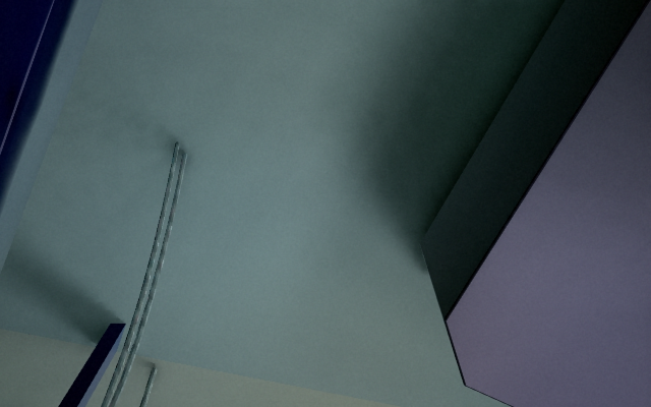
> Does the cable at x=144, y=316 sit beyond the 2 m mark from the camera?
no
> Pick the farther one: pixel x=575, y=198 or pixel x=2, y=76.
pixel x=575, y=198
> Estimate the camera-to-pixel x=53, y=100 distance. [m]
0.171 m
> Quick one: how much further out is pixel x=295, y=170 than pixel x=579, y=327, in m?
0.205 m
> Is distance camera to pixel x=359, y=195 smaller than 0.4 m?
no
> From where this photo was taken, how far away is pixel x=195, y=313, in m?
1.004 m
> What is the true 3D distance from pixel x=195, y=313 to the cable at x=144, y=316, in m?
0.297 m
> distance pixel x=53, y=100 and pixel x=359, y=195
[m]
0.778 m
